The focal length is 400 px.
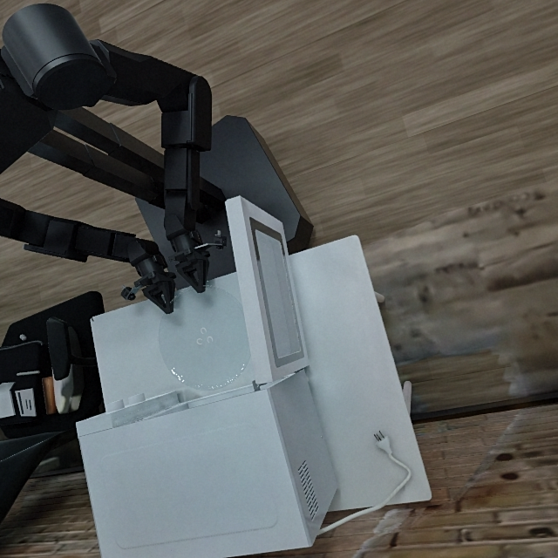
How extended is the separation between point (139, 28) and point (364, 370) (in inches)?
86.40

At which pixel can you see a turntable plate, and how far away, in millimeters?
[213,360], 978 millimeters

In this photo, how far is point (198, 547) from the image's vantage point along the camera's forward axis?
73.7cm

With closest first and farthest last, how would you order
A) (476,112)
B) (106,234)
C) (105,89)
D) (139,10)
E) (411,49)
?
(105,89)
(106,234)
(476,112)
(411,49)
(139,10)

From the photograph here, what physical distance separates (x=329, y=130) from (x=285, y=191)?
1.417 feet

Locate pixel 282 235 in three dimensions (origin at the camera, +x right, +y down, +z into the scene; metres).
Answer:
(0.010, -0.105, 0.972)

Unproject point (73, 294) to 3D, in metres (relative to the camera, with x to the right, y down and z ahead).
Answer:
(-1.106, 0.082, 2.160)

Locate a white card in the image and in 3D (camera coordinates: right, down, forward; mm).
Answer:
[27, 398], at (-965, 456, 1538)

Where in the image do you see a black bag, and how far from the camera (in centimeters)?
[23,358], 156.5 centimeters

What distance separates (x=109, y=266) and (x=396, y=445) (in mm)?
1723

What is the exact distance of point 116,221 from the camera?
210.1 centimetres

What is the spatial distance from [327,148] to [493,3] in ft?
2.757

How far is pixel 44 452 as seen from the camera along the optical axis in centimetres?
135.1

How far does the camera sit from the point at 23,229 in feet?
3.481

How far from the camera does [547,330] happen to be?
4.771 feet

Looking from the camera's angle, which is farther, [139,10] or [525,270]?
[139,10]

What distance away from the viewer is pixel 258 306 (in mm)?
734

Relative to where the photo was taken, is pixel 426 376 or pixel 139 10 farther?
pixel 139 10

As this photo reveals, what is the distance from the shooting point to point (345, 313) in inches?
36.96

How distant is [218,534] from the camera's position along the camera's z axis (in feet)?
2.379
